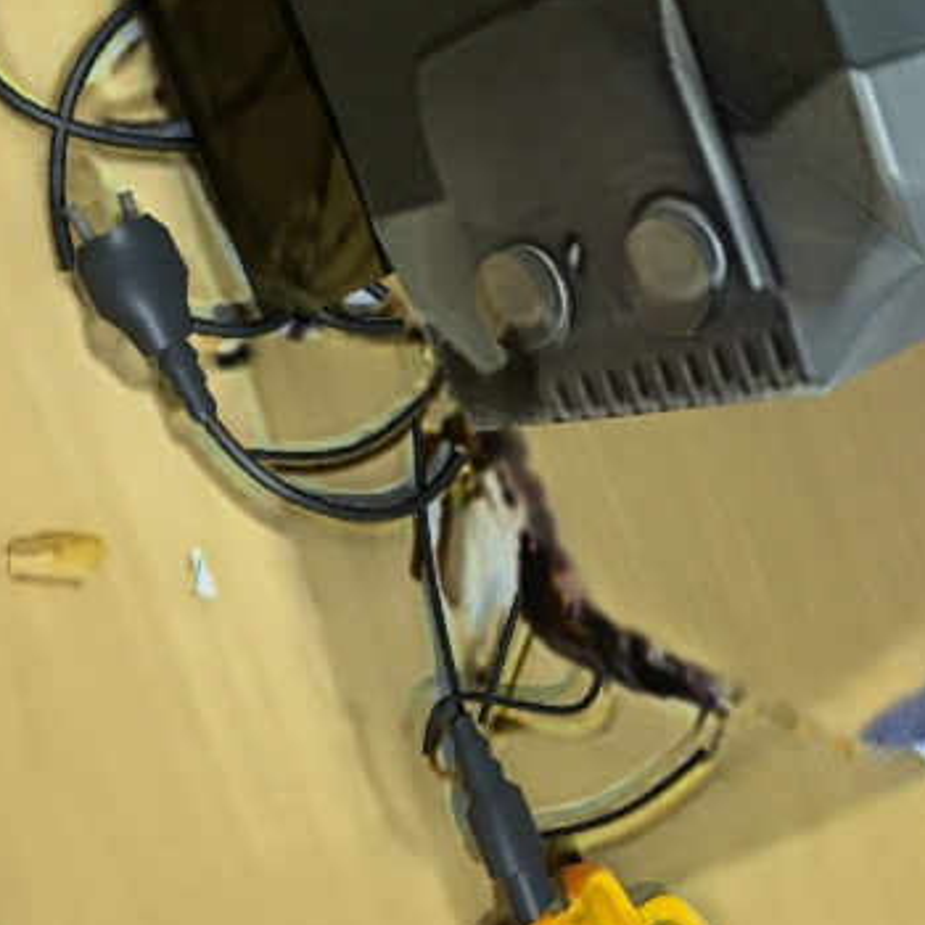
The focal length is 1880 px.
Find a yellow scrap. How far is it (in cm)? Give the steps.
Position in the image: (75, 566)
Endpoints: (8, 557), (92, 557)
Size in the image = 92 - 8 = 84 px
Real size ≈ 2.1 cm
Distance = focal length × real size / size in the image = 1880 × 2.1 / 84 = 47.0 cm
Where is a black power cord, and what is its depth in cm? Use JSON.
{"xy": [91, 48], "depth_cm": 49.4}
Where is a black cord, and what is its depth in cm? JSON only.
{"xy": [463, 699], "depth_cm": 51.6}
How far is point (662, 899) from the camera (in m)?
0.543
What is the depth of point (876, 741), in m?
0.614
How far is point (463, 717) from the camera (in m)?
0.514
